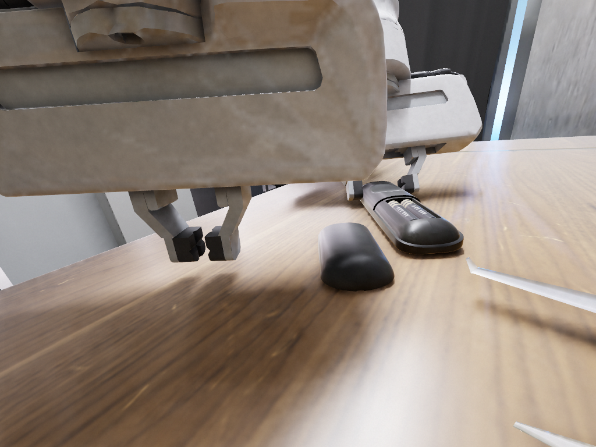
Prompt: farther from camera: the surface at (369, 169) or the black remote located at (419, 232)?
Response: The black remote located at (419, 232).

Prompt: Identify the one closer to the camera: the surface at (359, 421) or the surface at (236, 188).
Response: The surface at (359, 421).

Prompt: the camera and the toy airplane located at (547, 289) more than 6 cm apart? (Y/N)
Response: Y.

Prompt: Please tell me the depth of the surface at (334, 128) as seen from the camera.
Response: Roughly 9.9 cm.

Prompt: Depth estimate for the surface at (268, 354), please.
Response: Roughly 9.1 cm.

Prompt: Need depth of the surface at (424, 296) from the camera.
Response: Roughly 11.2 cm.

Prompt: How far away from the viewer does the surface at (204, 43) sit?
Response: Roughly 9.0 cm.

